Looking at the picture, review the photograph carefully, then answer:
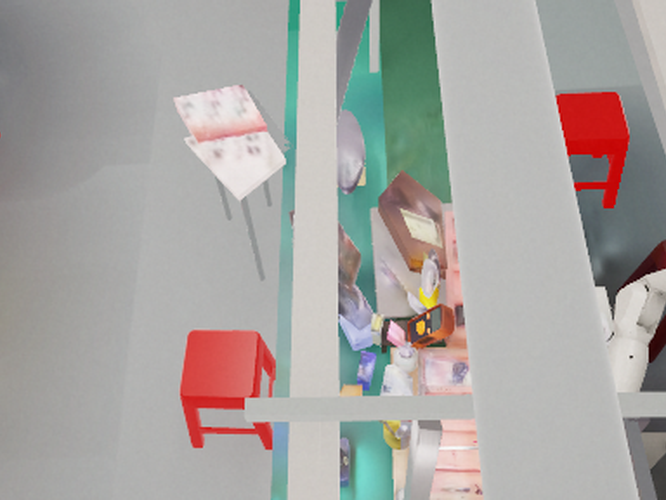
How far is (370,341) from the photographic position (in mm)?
2556

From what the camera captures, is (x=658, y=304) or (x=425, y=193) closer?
(x=658, y=304)

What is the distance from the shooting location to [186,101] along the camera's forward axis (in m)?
3.110

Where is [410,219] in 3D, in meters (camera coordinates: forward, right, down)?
(2.643, 0.257, -0.101)

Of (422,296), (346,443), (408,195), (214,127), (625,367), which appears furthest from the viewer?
(214,127)

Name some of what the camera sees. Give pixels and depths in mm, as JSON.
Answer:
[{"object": "white pink folded slab", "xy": [252, 162], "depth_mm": 2982}]

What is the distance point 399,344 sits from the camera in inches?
97.91

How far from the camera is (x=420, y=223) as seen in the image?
8.645 feet

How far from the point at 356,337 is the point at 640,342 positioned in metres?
0.842

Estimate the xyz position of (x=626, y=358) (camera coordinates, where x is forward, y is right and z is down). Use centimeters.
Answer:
(212.9, 78.1, 28.8)

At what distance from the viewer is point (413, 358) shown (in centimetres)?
240.2

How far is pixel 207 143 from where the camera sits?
303.9cm

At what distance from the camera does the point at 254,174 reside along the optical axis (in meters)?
2.951

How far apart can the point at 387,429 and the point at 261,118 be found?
1.336 meters

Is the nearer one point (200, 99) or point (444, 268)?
point (444, 268)

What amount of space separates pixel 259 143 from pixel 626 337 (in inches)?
60.12

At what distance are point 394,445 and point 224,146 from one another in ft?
4.414

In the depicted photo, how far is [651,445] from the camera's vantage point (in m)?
2.890
